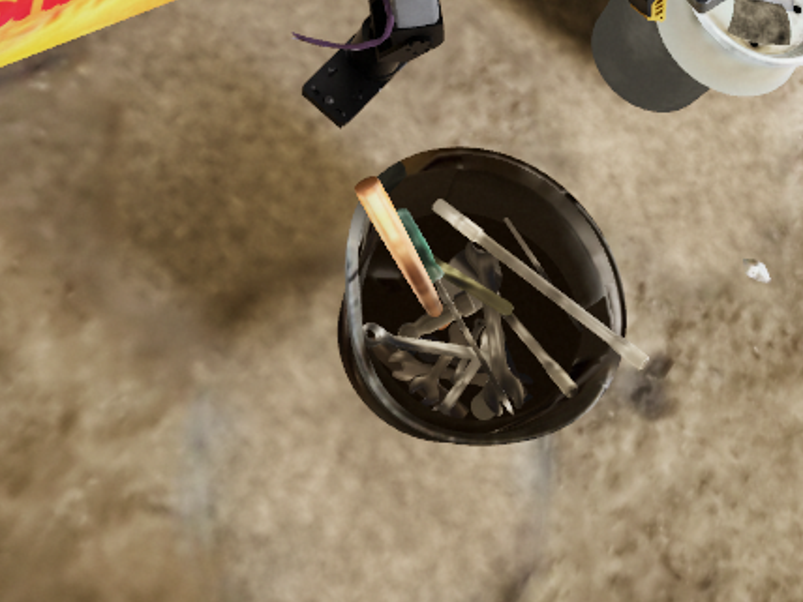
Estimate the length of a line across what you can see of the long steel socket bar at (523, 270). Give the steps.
Real size ≈ 30.1 cm
Edges: (435, 203), (645, 364)
Size in the image = √((645 − 435)² + (364 − 203)²) = 265 px
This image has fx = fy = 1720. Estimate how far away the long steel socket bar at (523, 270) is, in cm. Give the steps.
Depth = focal length × real size ÷ size in the image = 1720 × 30.1 ÷ 265 = 195.4 cm
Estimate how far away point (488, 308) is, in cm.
193.5
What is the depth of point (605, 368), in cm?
187.4
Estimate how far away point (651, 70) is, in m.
2.148
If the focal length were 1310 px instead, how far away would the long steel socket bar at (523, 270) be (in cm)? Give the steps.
Depth = focal length × real size ÷ size in the image = 1310 × 30.1 ÷ 265 = 148.8 cm
